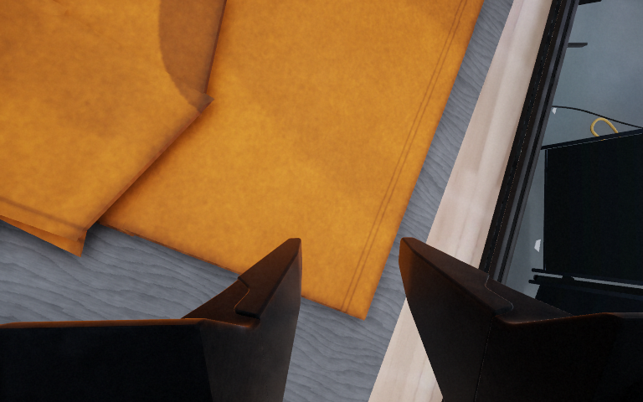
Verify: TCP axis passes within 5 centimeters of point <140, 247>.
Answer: no
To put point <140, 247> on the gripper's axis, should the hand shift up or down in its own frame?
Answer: down
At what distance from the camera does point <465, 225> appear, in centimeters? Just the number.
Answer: 33.6
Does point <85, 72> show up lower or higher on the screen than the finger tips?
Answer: higher
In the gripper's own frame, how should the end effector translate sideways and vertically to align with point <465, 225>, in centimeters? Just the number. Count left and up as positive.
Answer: -13.8, -8.4
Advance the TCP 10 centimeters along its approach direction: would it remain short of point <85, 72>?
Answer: no
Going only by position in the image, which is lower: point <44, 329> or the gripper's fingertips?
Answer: point <44, 329>
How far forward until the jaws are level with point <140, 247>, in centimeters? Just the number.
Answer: 3.8
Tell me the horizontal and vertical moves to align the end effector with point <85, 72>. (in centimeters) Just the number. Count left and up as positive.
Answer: 10.7, 5.9
